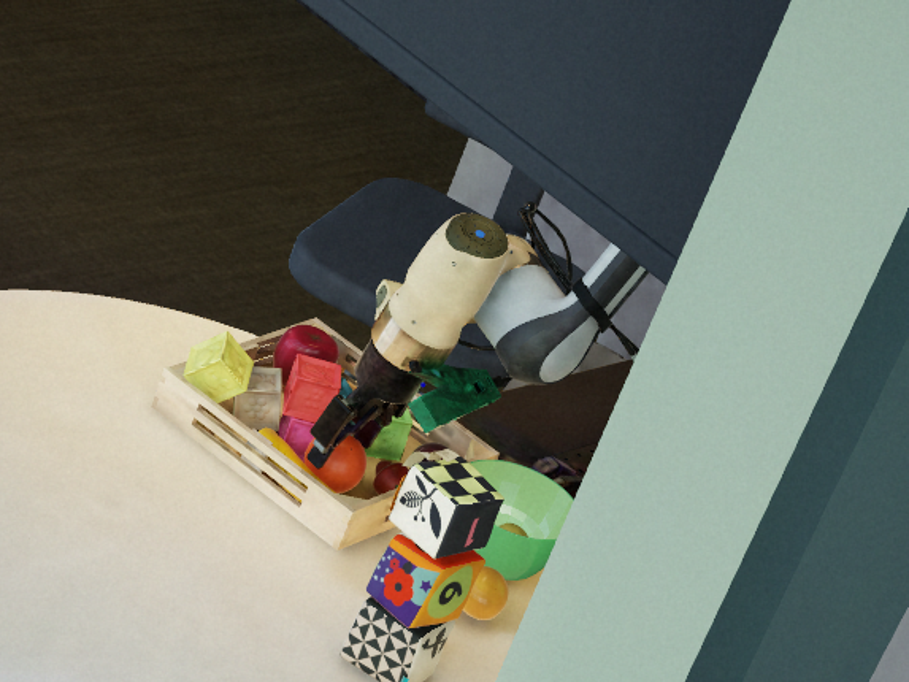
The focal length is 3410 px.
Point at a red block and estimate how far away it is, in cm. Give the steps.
Location: (300, 392)
Edge pixels: (303, 420), (320, 360)
Size in pixels = √((320 - 303)² + (420 - 360)²) = 62 px
Real size ≈ 7.4 cm
Distance = focal length · real size / size in pixels = 3410 · 7.4 / 62 = 407.0 cm
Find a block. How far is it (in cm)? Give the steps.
Location: (452, 497)
Edge pixels: (407, 472), (487, 542)
Size in pixels = √((487 - 407)² + (542 - 472)²) = 106 px
Real size ≈ 11.5 cm
Distance = focal length · real size / size in pixels = 3410 · 11.5 / 106 = 370.0 cm
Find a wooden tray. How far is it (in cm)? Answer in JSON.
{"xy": [192, 409], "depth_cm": 390.7}
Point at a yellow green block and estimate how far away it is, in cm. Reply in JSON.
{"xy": [229, 360], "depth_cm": 390.2}
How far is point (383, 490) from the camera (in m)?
3.922
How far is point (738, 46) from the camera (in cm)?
215.3
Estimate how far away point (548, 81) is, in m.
2.265
